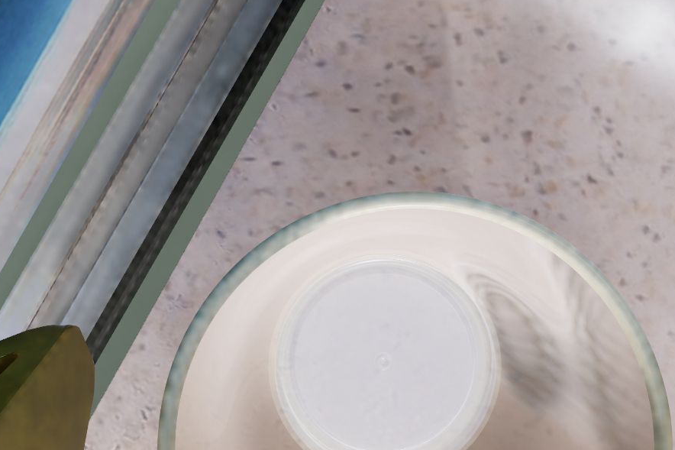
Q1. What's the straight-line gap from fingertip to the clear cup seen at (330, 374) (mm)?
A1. 68 mm.

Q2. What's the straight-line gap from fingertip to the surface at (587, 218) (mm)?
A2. 93 mm.

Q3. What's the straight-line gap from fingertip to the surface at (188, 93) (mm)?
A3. 160 mm.

